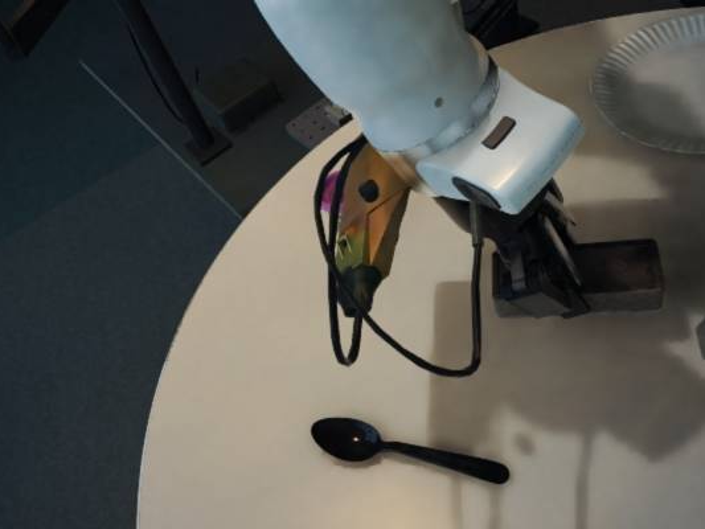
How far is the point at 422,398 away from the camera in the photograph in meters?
0.597

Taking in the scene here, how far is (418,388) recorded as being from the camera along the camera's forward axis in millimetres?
604

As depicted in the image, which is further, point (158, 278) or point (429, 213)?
point (158, 278)

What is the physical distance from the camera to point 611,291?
1.794ft

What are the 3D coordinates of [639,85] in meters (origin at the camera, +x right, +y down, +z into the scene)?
(0.294, -0.184, 0.753)

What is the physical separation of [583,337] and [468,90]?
0.273 metres

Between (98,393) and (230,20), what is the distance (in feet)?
3.955

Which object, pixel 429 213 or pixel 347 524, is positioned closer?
pixel 347 524

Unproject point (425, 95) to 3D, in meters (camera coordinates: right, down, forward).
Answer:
(0.040, -0.093, 0.400)

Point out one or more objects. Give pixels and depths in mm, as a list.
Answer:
- black plastic spoon [336, 431]: 591 mm

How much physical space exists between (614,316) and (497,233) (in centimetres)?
17.6

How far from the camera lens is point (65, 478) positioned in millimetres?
1971

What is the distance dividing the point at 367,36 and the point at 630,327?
35.1cm

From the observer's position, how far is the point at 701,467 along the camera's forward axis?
1.671 feet

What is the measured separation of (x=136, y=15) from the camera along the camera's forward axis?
3.333 feet

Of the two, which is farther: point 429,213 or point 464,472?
point 429,213

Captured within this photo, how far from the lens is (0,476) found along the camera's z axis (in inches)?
80.01

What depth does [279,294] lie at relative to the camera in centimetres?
70.8
